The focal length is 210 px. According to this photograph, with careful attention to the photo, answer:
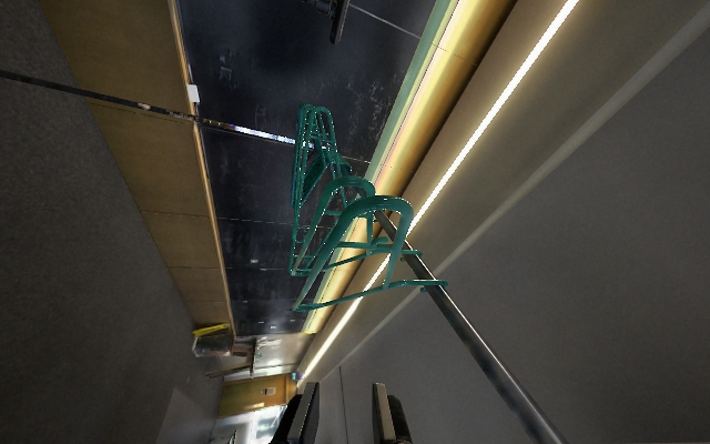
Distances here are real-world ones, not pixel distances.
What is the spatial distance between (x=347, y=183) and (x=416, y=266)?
0.857 feet

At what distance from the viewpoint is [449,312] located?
296mm

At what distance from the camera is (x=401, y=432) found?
0.087m

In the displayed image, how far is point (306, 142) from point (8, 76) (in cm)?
132.7

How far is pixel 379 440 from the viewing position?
0.080 metres

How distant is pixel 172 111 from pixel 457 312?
1360 mm

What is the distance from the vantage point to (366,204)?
11.2 cm

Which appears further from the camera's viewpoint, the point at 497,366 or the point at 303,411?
the point at 497,366

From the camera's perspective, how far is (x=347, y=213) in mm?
118

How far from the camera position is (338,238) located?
0.141m

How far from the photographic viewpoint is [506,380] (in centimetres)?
22.2

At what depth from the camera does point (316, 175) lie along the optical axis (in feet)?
2.961

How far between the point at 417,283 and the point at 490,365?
0.117 meters

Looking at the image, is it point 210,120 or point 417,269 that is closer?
point 417,269

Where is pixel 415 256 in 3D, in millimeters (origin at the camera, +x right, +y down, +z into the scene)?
(113, 65, 392)

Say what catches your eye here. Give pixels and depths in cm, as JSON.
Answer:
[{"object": "green hanger", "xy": [397, 204], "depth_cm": 11.4}, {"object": "dark metal bar", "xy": [543, 425], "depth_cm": 19.1}]

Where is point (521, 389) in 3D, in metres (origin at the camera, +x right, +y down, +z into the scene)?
(0.171, 0.171, 0.215)

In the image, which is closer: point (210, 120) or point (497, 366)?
point (497, 366)
